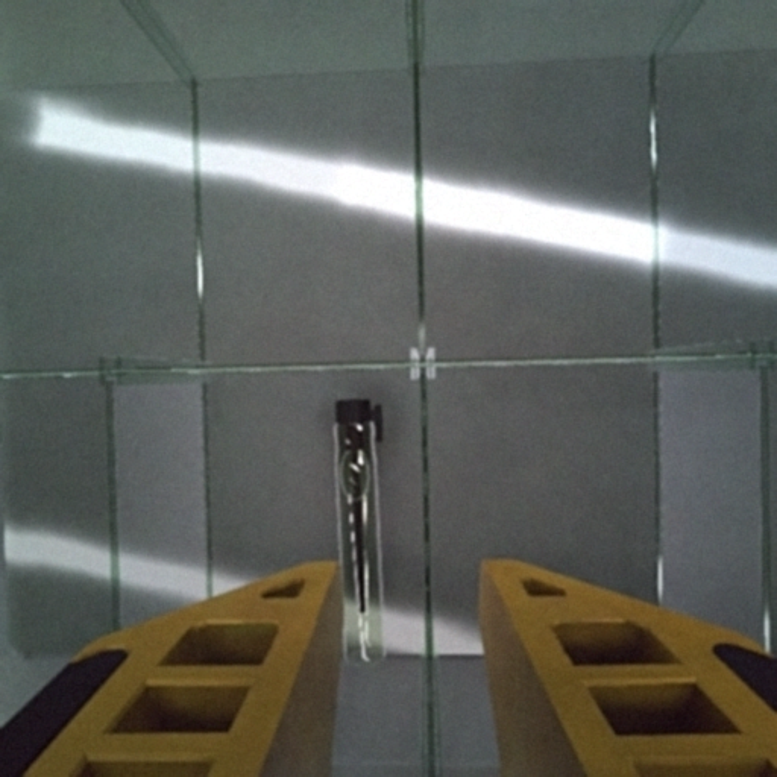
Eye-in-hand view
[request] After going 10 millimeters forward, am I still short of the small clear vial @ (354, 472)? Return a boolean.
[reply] True
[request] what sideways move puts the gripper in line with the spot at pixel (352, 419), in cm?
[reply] left 1.0
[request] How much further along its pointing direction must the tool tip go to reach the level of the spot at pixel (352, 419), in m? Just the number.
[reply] 0.030
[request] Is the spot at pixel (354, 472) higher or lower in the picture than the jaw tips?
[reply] Higher
